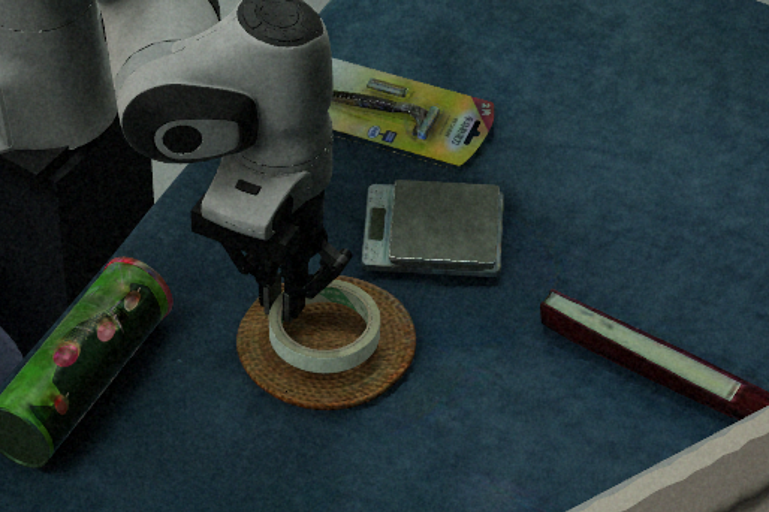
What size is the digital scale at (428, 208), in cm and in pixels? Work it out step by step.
Physical span ≈ 12.7 cm
Edges: (365, 223), (502, 231)
Span in the image = √((502 - 365)² + (231 - 223)²) = 137 px
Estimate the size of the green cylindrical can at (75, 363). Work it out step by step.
Physical span ≈ 21.5 cm
Edges: (1, 454), (153, 270)
Span in the image = √((153 - 1)² + (454 - 270)²) = 239 px
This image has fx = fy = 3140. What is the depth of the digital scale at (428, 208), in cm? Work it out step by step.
Depth = focal length · physical span / span in the image = 3140 · 12.7 / 137 = 291.1 cm
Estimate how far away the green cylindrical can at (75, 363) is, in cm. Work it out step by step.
Depth = focal length · physical span / span in the image = 3140 · 21.5 / 239 = 282.5 cm
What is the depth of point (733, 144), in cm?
300.3
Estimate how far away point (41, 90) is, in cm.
291.2
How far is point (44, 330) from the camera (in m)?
3.131
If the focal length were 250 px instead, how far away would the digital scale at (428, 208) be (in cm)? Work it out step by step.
Depth = focal length · physical span / span in the image = 250 · 12.7 / 137 = 23.2 cm
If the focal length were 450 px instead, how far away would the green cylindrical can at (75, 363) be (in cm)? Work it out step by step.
Depth = focal length · physical span / span in the image = 450 · 21.5 / 239 = 40.5 cm
